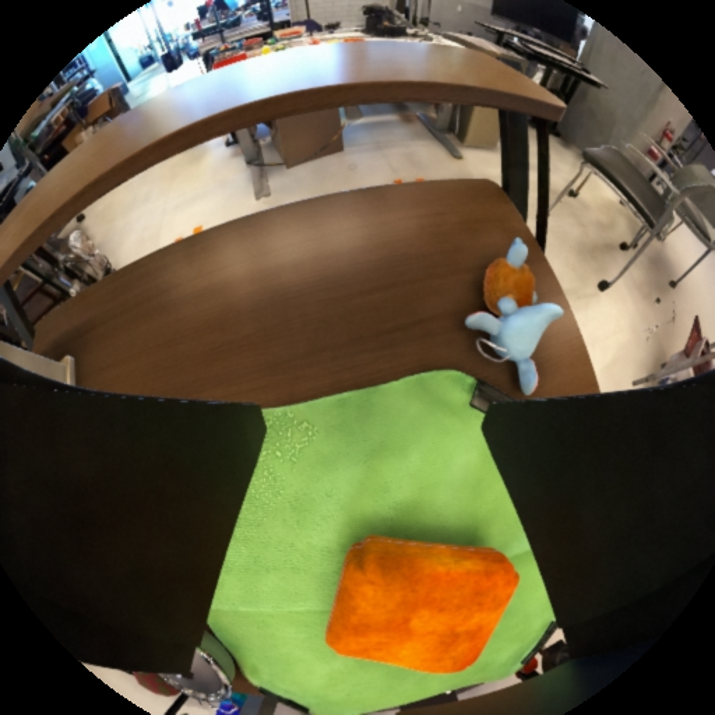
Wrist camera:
Estimate the distance from the camera to point [347, 369]. (in centimetres) Don't use digits.

nineteen centimetres

What is the depth value of the orange block @ [401, 590] in centimetres? Don't use digits.

eleven centimetres

How far into the scene is the silver pot @ [211, 641], counting from the camera in centimetres? Don't use digits.

twelve centimetres

